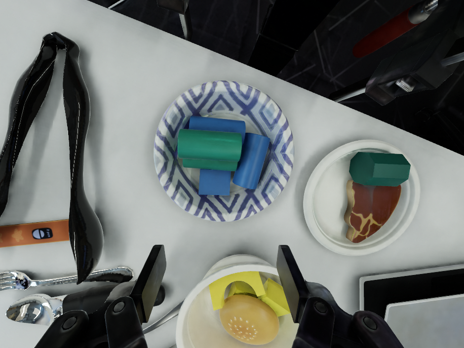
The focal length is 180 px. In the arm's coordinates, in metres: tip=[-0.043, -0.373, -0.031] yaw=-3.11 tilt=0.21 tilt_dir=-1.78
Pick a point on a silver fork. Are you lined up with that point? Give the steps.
Silver fork: pixel (25, 281)
Going straight down, the gripper lands at: (219, 214)
Offset right in the picture ≈ -0.241 m
Offset up in the picture ≈ -0.092 m
Picture right, in the arm's axes = (cos(yaw), sin(yaw)) = (cos(-3.11), sin(-3.11)) = (-1.000, -0.032)
Picture up, in the arm's axes = (-sin(yaw), cos(yaw)) = (0.032, -1.000)
Move = offset right × picture right + offset up × picture up = -0.241 × (-1.000, -0.032) + (-0.092) × (0.032, -1.000) = (0.238, 0.100) m
Goal = tip + move = (-0.043, -0.373) + (0.238, 0.100) = (0.195, -0.273) m
Distance to move = √(0.238² + 0.100²) = 0.258 m
Lined up (within 0.02 m)? 0.258 ≥ 0.02, so no
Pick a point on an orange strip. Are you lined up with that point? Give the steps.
Orange strip: pixel (54, 228)
Going straight down, the gripper lands at: (219, 214)
Offset right in the picture ≈ -0.202 m
Offset up in the picture ≈ -0.026 m
Picture right, in the arm's axes = (cos(yaw), sin(yaw)) = (cos(-3.11), sin(-3.11)) = (-1.000, -0.032)
Picture up, in the arm's axes = (-sin(yaw), cos(yaw)) = (0.032, -1.000)
Move = offset right × picture right + offset up × picture up = -0.202 × (-1.000, -0.032) + (-0.026) × (0.032, -1.000) = (0.201, 0.032) m
Goal = tip + move = (-0.043, -0.373) + (0.201, 0.032) = (0.158, -0.341) m
Distance to move = √(0.201² + 0.032²) = 0.204 m
Lined up (within 0.02 m)? 0.204 ≥ 0.02, so no
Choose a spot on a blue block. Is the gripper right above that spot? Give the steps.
Blue block: pixel (255, 153)
Going straight down, the gripper lands at: (219, 214)
Offset right in the picture ≈ 0.040 m
Offset up in the picture ≈ 0.066 m
Picture right, in the arm's axes = (cos(yaw), sin(yaw)) = (cos(-3.11), sin(-3.11)) = (-1.000, -0.032)
Picture up, in the arm's axes = (-sin(yaw), cos(yaw)) = (0.032, -1.000)
Move = offset right × picture right + offset up × picture up = 0.040 × (-1.000, -0.032) + 0.066 × (0.032, -1.000) = (-0.038, -0.067) m
Goal = tip + move = (-0.043, -0.373) + (-0.038, -0.067) = (-0.081, -0.440) m
Distance to move = √((-0.038)² + (-0.067)²) = 0.077 m
Lined up (within 0.02 m)? 0.077 ≥ 0.02, so no
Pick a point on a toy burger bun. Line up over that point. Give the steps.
Toy burger bun: pixel (242, 315)
Going straight down, the gripper lands at: (219, 214)
Offset right in the picture ≈ 0.026 m
Offset up in the picture ≈ -0.120 m
Picture right, in the arm's axes = (cos(yaw), sin(yaw)) = (cos(-3.11), sin(-3.11)) = (-1.000, -0.032)
Picture up, in the arm's axes = (-sin(yaw), cos(yaw)) = (0.032, -1.000)
Move = offset right × picture right + offset up × picture up = 0.026 × (-1.000, -0.032) + (-0.120) × (0.032, -1.000) = (-0.030, 0.119) m
Goal = tip + move = (-0.043, -0.373) + (-0.030, 0.119) = (-0.073, -0.254) m
Distance to move = √((-0.030)² + 0.119²) = 0.123 m
Lined up already (within 0.02 m)? 0.123 ≥ 0.02, so no
